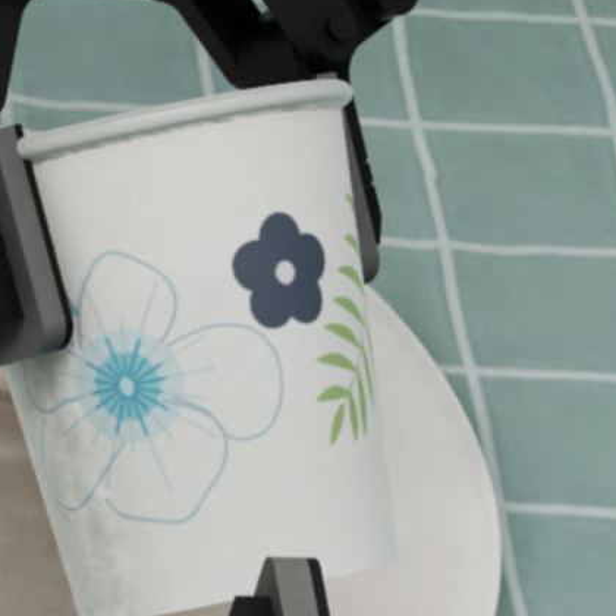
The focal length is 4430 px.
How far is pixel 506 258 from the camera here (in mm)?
986

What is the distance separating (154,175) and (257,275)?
0.078 ft

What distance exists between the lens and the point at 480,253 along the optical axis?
3.234 ft

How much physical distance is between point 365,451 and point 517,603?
0.596 feet

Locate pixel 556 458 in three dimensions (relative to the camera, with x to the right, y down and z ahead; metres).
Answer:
(0.053, 0.032, 0.946)

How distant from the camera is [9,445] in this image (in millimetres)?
842

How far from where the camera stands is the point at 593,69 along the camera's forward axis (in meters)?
1.04

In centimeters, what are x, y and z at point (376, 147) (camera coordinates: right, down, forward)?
(1.5, -3.6, 100.3)

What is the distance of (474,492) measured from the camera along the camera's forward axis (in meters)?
0.91

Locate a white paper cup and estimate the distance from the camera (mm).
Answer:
(242, 341), 725 mm

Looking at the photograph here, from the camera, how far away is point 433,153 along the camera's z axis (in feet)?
3.30

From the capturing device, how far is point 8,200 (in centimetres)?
72.1

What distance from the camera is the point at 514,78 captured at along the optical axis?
3.378 feet

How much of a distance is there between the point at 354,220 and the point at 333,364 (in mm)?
29

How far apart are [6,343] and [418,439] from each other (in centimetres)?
21.1
